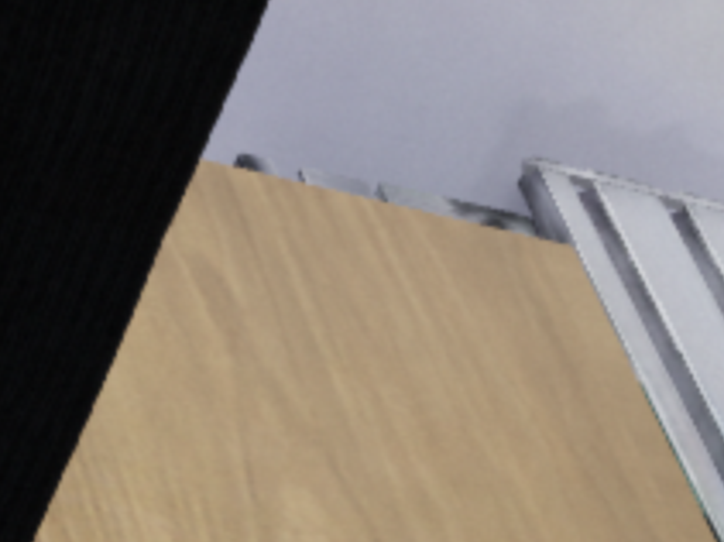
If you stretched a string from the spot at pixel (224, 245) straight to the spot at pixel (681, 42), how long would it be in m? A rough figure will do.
about 0.20 m
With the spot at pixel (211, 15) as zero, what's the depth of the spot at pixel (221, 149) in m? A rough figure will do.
about 0.81 m
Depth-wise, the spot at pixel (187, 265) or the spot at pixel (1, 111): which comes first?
the spot at pixel (1, 111)
